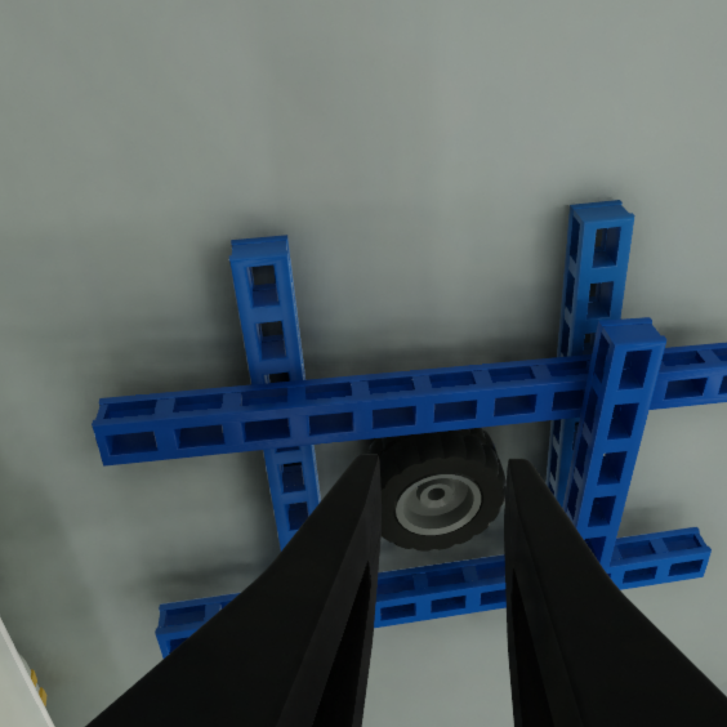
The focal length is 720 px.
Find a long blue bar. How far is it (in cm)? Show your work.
Location: (259, 356)
Edge pixels: (257, 237), (274, 373)
Size in the image = sqrt((274 - 257)^2 + (373 - 237)^2) = 137 px
Real size ≈ 2.6 cm
Depth = focal length * real size / size in the image = 720 * 2.6 / 137 = 13.7 cm
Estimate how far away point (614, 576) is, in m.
0.170
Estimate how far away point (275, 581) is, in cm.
7.1
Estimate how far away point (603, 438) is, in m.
0.134
